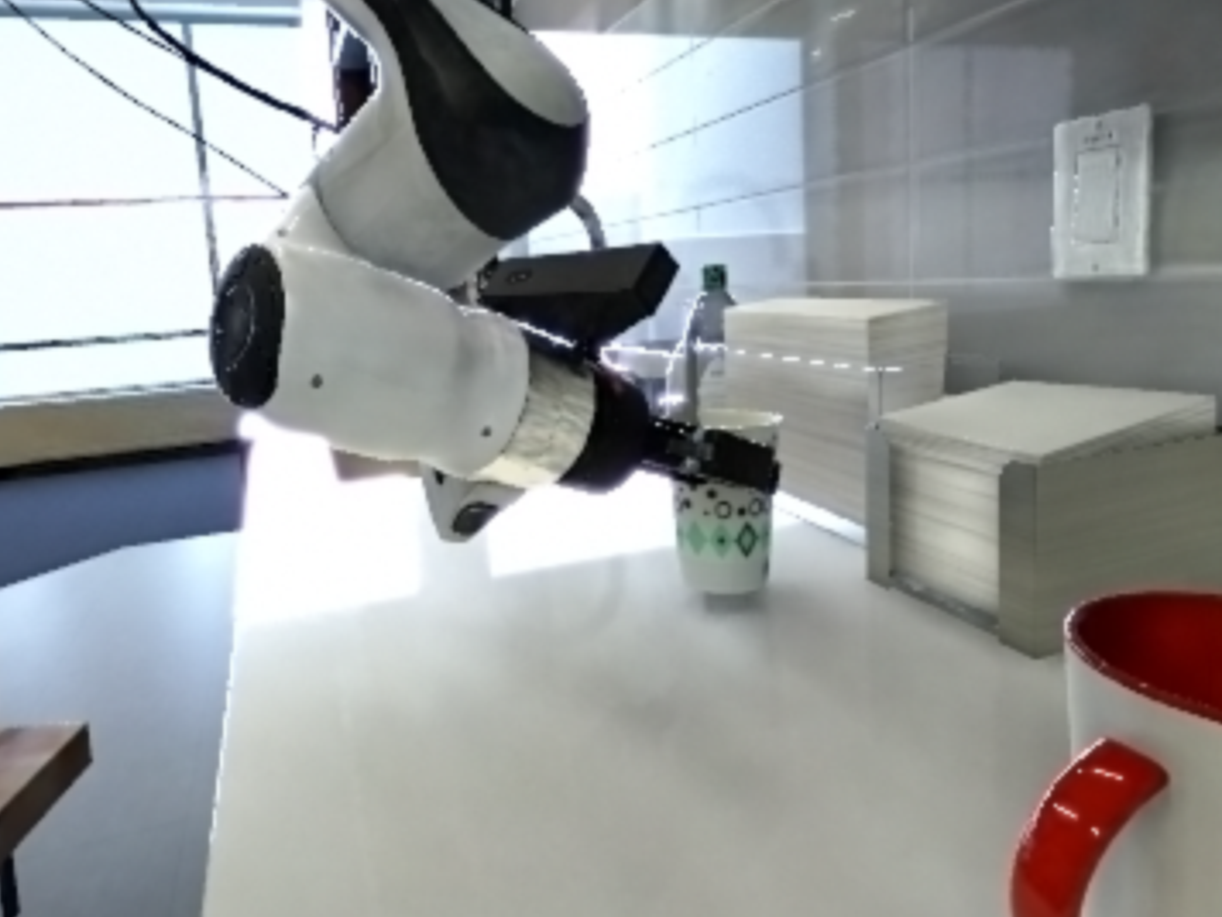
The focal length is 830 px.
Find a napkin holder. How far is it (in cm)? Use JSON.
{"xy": [1127, 544], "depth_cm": 47.2}
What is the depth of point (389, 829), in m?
0.351
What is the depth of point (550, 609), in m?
0.573
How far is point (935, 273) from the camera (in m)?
0.739
